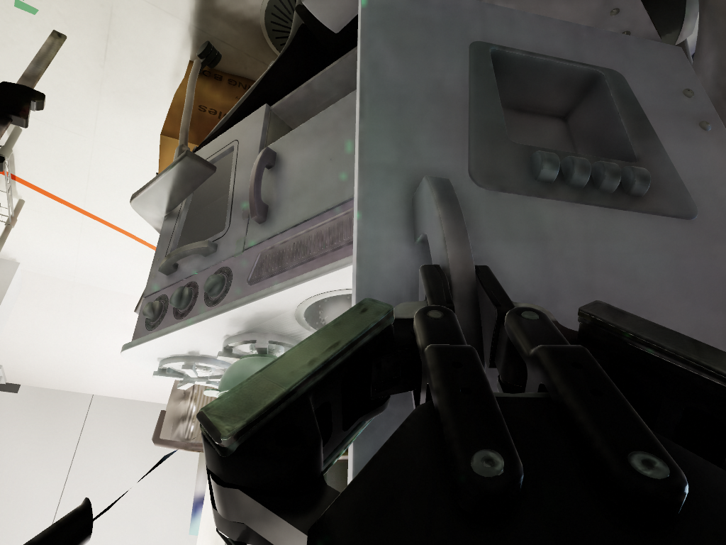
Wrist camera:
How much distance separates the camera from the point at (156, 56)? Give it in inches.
48.4
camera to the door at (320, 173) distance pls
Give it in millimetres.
561
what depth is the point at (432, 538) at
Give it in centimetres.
6.6
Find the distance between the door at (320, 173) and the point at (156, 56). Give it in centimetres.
97.0
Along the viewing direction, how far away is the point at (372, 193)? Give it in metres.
0.207
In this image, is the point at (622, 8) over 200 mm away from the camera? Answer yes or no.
Yes
